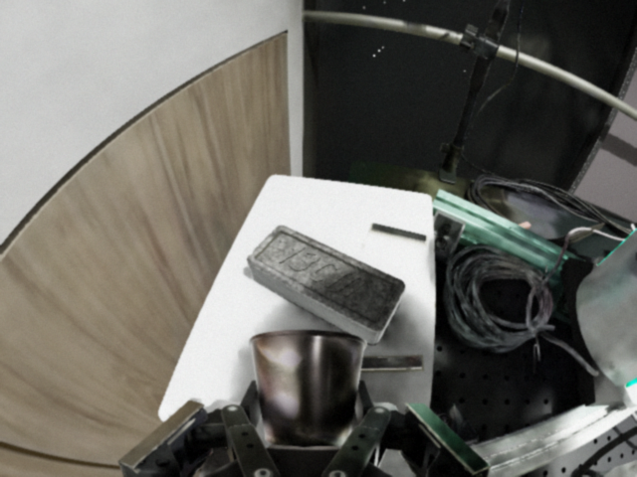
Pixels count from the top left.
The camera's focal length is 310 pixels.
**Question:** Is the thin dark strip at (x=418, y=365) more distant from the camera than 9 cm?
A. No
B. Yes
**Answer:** B

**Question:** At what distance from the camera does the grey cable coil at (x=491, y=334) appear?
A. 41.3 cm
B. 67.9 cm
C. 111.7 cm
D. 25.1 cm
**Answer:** D

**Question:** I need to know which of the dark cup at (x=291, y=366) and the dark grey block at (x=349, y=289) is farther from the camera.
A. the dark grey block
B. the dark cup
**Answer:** A

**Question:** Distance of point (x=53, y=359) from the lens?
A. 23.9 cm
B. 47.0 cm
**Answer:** A

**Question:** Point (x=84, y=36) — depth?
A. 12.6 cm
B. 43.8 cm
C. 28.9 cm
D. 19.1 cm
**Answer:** D

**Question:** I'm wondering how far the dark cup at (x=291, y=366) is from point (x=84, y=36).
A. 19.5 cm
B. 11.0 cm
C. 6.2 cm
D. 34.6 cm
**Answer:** D

